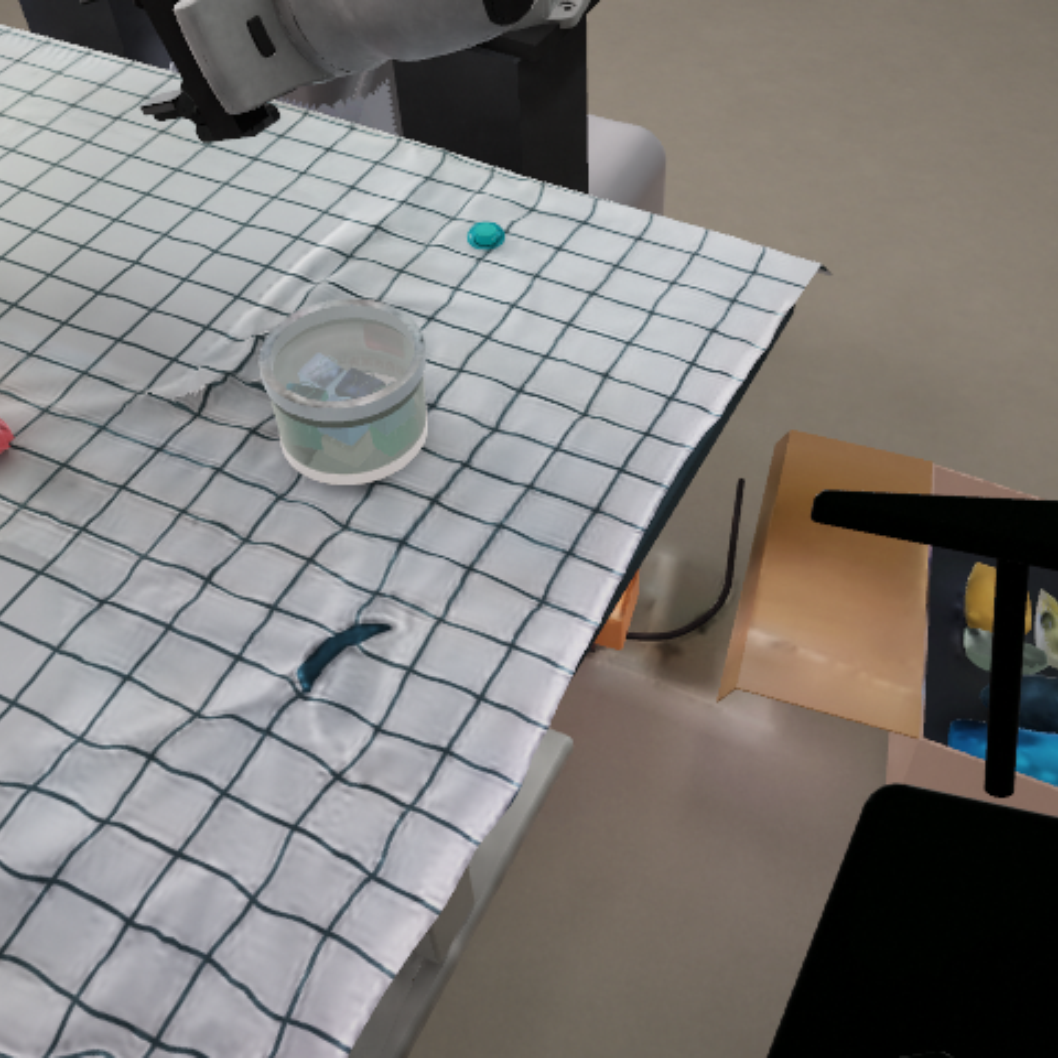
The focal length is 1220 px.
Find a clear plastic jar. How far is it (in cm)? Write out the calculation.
Location: (397, 435)
Edge pixels: (282, 447), (427, 424)
Size in pixels = sqrt((427 - 282)^2 + (447 - 424)^2) = 147 px
Physical size: about 9.3 cm
Depth = focal length * physical size / size in pixels = 1220 * 9.3 / 147 = 77.2 cm
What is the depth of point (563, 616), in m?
0.723
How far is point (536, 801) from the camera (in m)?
1.422
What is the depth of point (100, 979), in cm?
58.1
